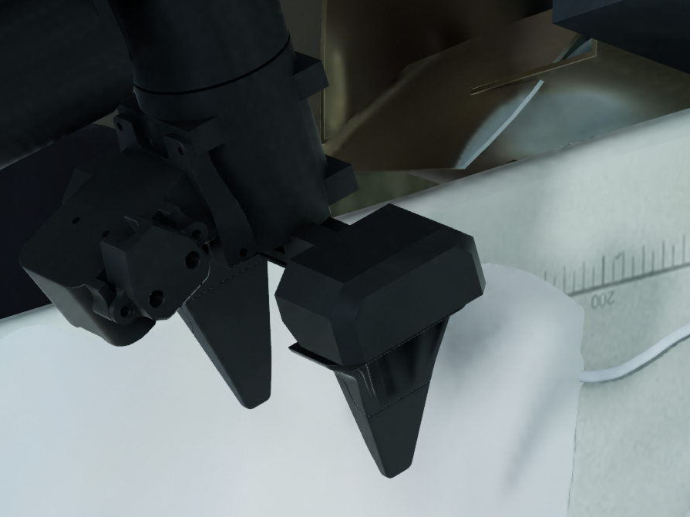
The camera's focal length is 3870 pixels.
Operator: Find which of the white strip at pixel column 607, row 374 and the point at column 496, row 131 lies farther from the camera.
(a) the white strip at pixel column 607, row 374
(b) the point at column 496, row 131
Robot: (b) the point at column 496, row 131
Operator: Could you estimate how far the point at column 190, row 186 is from the camera?
(a) 1.32 meters
(b) 0.72 meters
Robot: (a) 1.32 meters
Operator: For this image, determine the depth of the point at column 273, row 470.
(a) 3.30 meters
(b) 1.51 meters
Robot: (b) 1.51 meters
